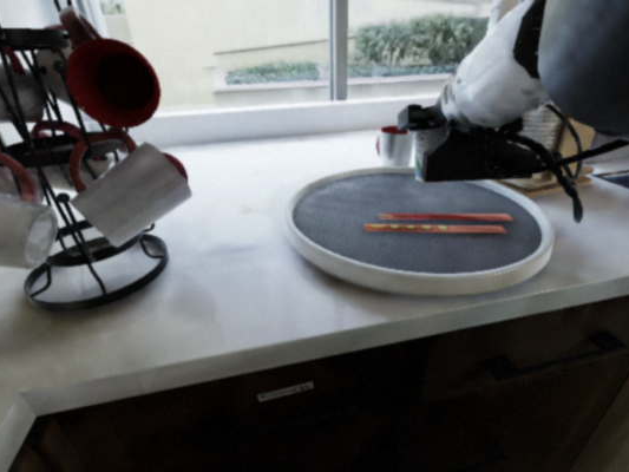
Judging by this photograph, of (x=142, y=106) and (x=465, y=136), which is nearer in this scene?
(x=465, y=136)

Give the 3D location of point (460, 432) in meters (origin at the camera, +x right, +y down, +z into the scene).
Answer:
(0.252, 0.338, 0.572)

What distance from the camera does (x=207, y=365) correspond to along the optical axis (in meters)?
0.37

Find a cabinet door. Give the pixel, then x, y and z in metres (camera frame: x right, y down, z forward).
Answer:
(474, 421), at (0.273, 0.316, 0.566)

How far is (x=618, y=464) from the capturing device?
0.83 m

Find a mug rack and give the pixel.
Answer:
[28,41]

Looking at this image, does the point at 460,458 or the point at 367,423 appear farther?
the point at 460,458

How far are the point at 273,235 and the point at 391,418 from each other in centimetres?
34.9

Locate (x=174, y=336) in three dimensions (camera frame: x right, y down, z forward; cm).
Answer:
(-16.4, 11.8, 39.0)

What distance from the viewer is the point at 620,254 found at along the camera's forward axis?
506 millimetres

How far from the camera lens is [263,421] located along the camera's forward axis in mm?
442

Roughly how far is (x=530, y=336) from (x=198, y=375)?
0.46 metres

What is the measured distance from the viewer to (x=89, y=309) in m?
0.44

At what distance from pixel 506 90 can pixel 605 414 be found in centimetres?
75.1

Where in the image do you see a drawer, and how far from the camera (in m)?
(602, 332), 0.527 m

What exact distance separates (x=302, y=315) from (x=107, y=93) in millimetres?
386

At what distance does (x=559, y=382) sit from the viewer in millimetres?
569

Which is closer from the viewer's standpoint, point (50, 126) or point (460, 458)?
point (50, 126)

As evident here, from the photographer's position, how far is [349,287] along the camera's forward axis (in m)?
0.46

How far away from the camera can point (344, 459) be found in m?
0.53

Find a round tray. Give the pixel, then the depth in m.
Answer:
(332, 244), 0.510 m
